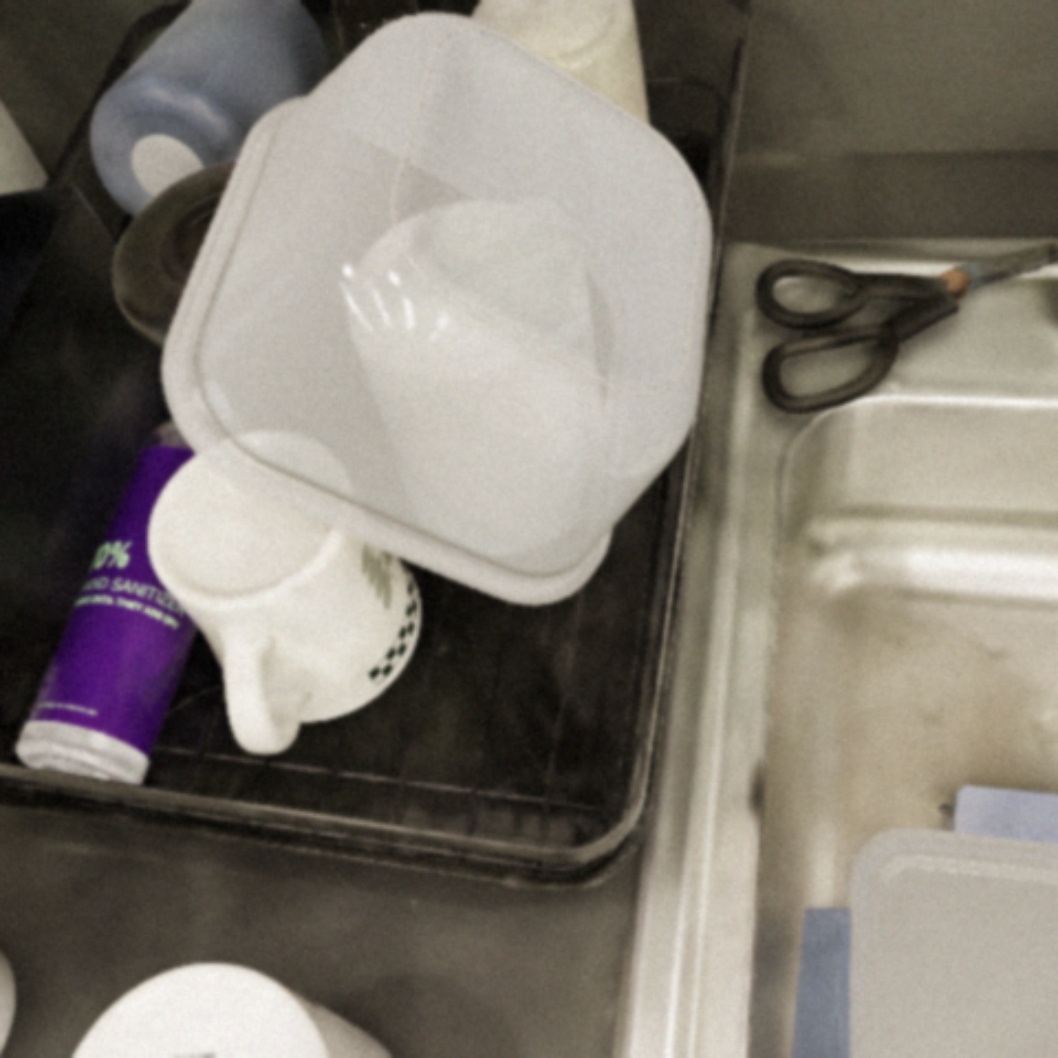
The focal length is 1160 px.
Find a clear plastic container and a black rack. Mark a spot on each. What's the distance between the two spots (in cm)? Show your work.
Clear plastic container: pixel (391, 320), depth ≈ 32.2 cm
Black rack: pixel (638, 737), depth ≈ 34.3 cm
Gap in the image plane ≈ 13.9 cm
Depth gap = 34.3 − 32.2 = 2.1 cm
Straight-line distance = √(gap in the image plane² + depth gap²) = √(13.9² + 2.1²) = 14.1 cm
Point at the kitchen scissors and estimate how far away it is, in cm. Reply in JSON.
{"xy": [929, 296], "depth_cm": 54.1}
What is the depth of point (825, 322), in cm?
54.7
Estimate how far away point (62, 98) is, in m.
0.682
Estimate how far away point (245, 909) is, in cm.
46.1
